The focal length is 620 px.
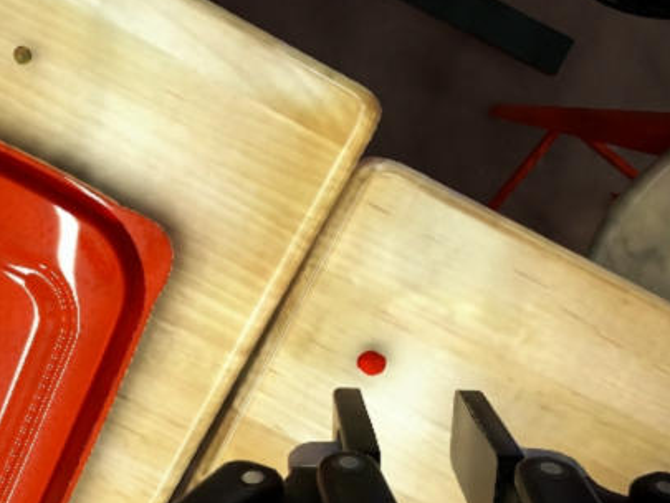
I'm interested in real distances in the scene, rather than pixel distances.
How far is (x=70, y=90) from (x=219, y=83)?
0.048 m

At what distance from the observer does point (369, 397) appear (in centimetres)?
21.7

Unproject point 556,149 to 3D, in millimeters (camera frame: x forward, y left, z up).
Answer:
(1185, -398, 185)

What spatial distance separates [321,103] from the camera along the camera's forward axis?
197 millimetres

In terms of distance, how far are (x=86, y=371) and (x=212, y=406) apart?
0.045m

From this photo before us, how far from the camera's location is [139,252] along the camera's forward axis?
0.621 feet

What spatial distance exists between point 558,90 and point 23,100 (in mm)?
1120

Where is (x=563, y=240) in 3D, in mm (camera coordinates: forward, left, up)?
(1216, -421, 20)

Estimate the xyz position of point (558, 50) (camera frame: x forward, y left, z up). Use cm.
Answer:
(105.0, -35.5, 32.3)

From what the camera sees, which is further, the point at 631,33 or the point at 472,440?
the point at 631,33

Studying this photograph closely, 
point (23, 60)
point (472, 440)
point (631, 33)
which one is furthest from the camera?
point (631, 33)

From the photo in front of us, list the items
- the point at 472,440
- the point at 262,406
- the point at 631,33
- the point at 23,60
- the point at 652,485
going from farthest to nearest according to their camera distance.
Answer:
the point at 631,33 → the point at 262,406 → the point at 23,60 → the point at 472,440 → the point at 652,485

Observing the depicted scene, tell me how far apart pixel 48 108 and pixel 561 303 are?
0.180 meters

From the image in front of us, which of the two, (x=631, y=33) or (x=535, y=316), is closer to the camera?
(x=535, y=316)

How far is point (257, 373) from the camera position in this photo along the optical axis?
0.698 feet

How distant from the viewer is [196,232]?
20.1 centimetres

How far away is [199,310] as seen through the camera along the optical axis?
0.677 ft

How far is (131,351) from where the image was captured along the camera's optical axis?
195 millimetres

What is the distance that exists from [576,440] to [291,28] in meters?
1.007

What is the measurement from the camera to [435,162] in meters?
1.169

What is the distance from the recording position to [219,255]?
8.01 inches

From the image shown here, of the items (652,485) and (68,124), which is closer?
(652,485)

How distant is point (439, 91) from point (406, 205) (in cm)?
99.4
